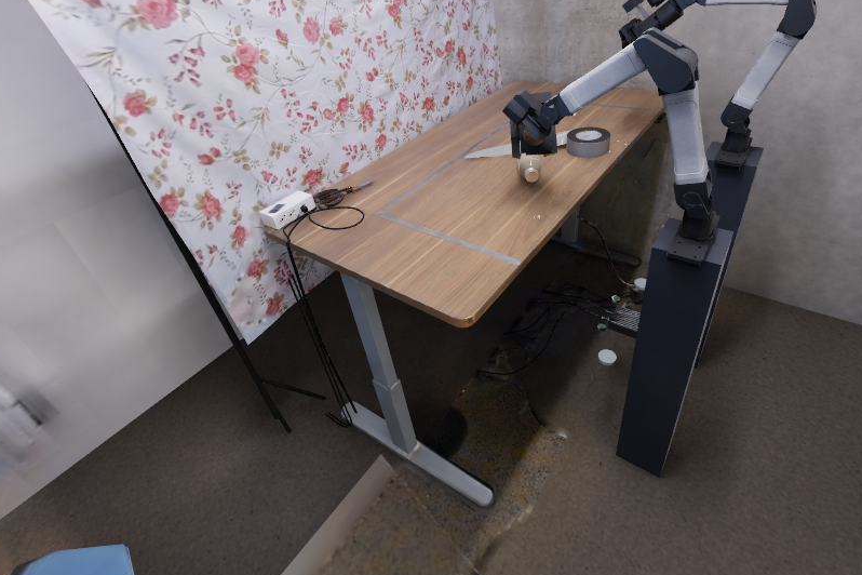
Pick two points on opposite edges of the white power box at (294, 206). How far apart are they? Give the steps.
Actual span ≈ 15.8 cm
Endpoints: (263, 223), (313, 196)
Span in pixels = √((313 − 263)² + (223 − 196)²) = 57 px
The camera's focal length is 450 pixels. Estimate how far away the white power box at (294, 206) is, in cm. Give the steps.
Distance from the camera = focal length × actual span / span in pixels = 450 × 15.8 / 57 = 124.7 cm
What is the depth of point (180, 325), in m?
1.897
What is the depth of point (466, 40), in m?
1.875
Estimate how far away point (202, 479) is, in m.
1.592
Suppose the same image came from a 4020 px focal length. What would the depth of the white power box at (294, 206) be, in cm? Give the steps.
Distance from the camera = focal length × actual span / span in pixels = 4020 × 15.8 / 57 = 1114.3 cm
